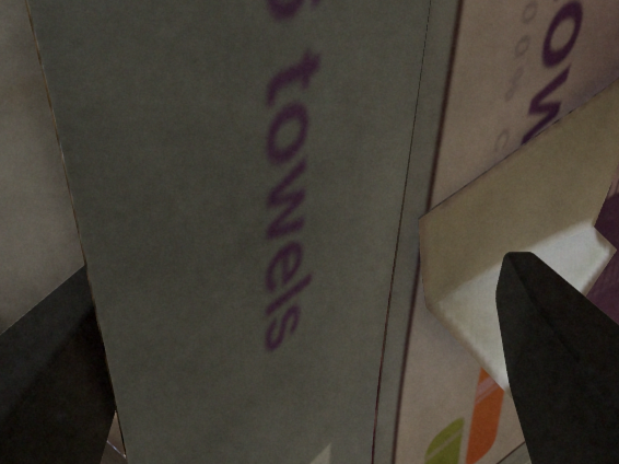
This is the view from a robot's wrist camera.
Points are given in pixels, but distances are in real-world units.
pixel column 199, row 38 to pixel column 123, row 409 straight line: 2.2in
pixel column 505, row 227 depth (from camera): 7.3in
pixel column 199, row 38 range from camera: 3.1in
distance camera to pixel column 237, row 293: 4.3in
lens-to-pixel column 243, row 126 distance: 3.6in
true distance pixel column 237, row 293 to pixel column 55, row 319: 1.2in
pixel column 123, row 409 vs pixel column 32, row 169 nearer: pixel column 123, row 409
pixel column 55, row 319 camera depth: 3.4in
